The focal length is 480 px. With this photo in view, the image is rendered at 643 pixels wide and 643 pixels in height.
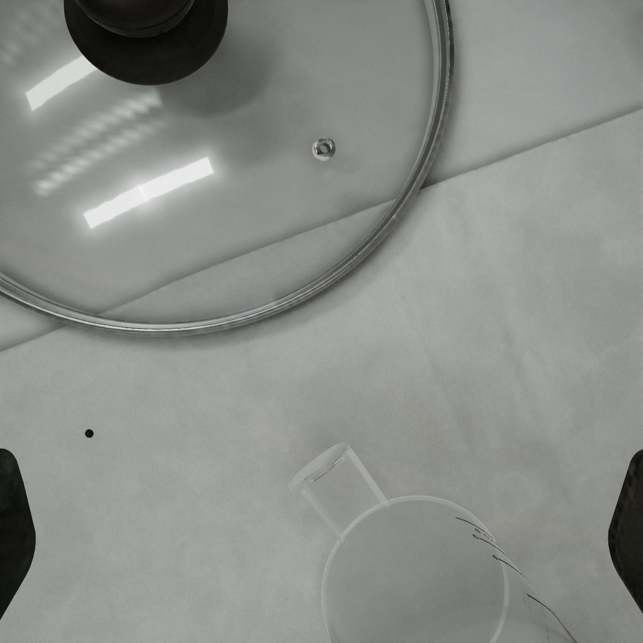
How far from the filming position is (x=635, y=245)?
22.1 centimetres

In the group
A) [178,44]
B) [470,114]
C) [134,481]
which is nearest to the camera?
[178,44]

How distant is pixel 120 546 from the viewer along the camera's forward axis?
0.200m

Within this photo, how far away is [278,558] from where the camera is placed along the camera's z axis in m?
0.205

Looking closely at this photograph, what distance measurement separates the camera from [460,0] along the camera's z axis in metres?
0.227

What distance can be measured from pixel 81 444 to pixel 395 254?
156mm

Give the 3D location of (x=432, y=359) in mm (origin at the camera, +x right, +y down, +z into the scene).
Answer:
(49, 17, 214)

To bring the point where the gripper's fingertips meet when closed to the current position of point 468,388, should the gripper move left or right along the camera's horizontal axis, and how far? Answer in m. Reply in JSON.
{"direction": "right", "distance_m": 0.065}

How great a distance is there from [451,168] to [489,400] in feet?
0.350

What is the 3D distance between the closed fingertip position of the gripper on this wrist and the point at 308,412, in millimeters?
127

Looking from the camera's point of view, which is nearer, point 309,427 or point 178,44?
point 178,44

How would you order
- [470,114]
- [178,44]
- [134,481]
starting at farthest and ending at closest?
[470,114]
[134,481]
[178,44]

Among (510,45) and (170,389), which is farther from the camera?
(510,45)

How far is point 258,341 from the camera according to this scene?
0.207 meters

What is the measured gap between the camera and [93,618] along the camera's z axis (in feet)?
0.653

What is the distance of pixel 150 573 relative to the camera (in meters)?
0.201

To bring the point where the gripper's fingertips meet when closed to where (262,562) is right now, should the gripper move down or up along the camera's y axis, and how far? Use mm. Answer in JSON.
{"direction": "down", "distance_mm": 82}

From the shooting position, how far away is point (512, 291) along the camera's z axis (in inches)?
8.51

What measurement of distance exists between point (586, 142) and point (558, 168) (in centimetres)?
1.9

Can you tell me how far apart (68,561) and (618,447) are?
24.1cm

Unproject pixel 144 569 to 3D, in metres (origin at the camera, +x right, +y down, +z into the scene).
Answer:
(-0.074, 0.103, 0.201)

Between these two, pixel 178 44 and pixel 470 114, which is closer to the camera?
pixel 178 44

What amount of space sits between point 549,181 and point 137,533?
0.237 metres

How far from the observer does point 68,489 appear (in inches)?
7.82

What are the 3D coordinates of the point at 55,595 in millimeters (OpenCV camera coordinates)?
(-109, 112, 198)

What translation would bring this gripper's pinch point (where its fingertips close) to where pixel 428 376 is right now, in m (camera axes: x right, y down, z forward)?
(0.047, 0.004, 0.131)

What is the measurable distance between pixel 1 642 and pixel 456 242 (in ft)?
0.829
